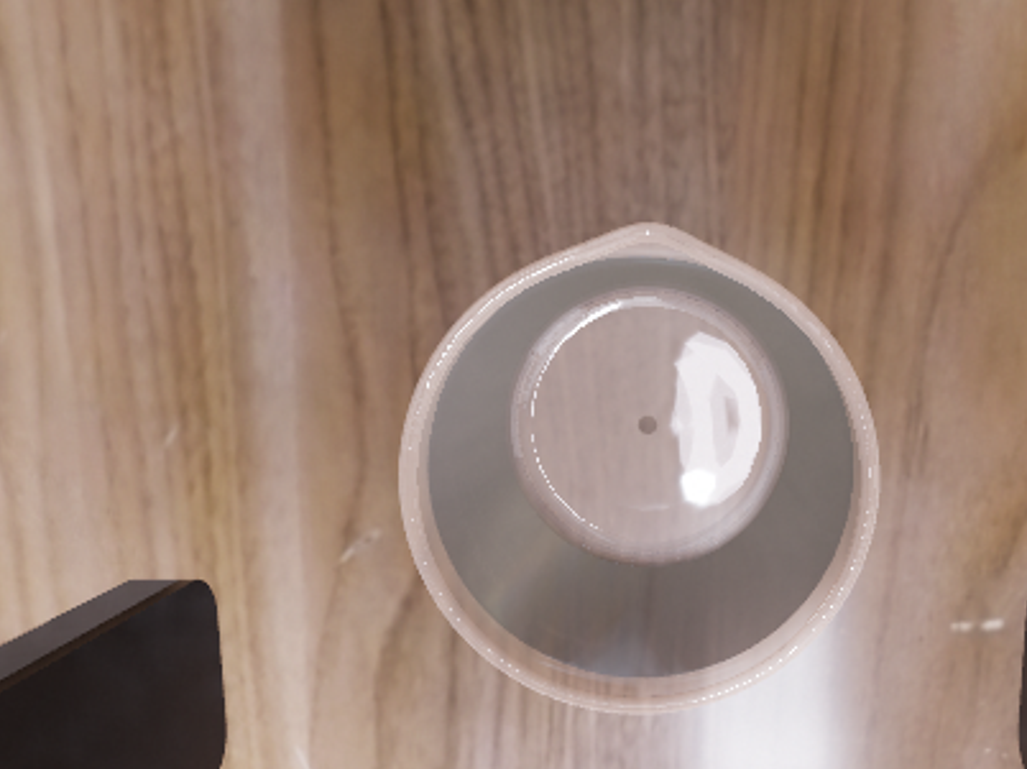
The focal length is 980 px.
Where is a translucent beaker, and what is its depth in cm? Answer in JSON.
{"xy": [683, 397], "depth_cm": 23.7}
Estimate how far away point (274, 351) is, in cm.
23.9
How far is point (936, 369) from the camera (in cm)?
23.6
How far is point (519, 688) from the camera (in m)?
0.252
